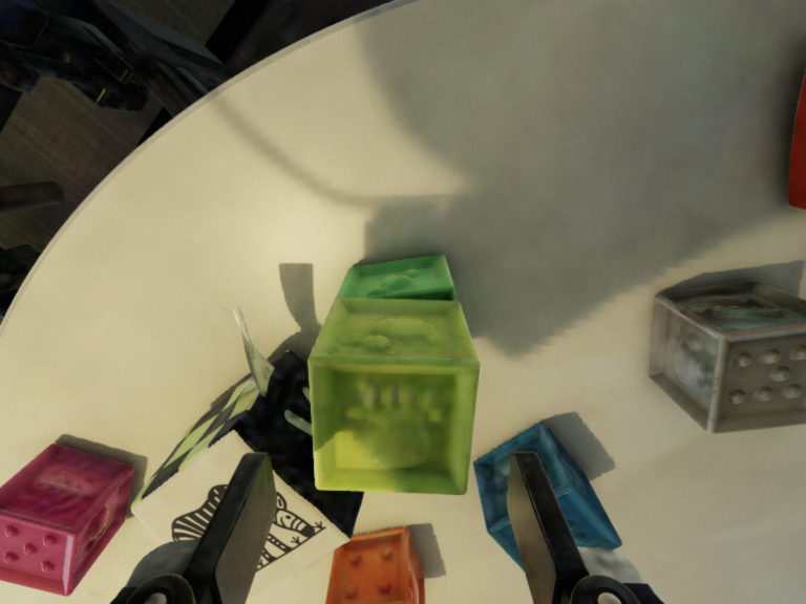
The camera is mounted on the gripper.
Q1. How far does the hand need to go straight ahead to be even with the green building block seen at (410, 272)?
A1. 0.102 m

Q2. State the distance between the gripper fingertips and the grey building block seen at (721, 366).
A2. 0.162 m

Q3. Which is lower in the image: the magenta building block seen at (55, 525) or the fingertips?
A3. the magenta building block seen at (55, 525)

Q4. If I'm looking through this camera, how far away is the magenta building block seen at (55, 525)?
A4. 0.233 m

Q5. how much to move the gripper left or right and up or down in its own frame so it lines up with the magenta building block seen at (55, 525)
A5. 0.189 m left, then 0.108 m down

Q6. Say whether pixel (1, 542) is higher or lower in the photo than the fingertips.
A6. lower

